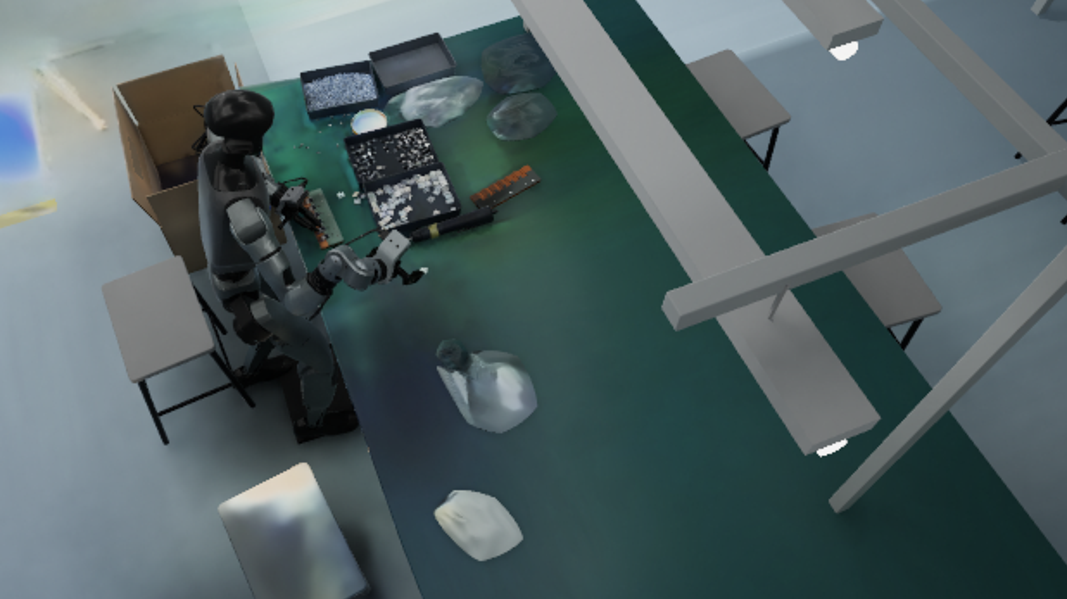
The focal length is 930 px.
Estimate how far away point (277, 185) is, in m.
2.32
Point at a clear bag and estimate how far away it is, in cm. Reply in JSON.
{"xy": [532, 113], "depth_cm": 251.6}
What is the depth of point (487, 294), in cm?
223.5
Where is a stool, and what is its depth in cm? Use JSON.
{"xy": [304, 530], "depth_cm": 223.8}
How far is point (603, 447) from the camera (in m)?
2.01
